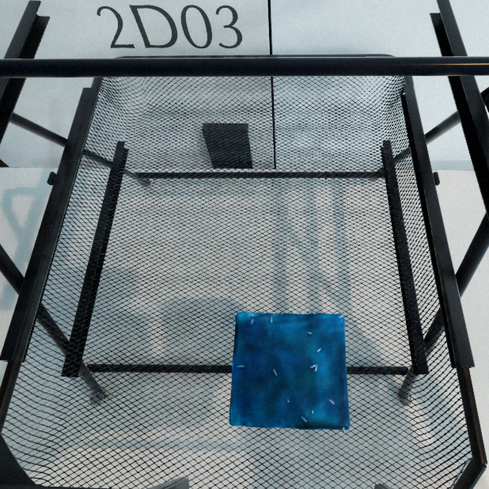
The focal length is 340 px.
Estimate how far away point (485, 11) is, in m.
0.275
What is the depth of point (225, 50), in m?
0.311
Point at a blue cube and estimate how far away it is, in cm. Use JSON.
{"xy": [284, 361], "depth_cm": 17.3}
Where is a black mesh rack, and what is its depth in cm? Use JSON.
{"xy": [11, 80], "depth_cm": 20.8}
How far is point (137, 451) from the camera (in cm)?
30.7
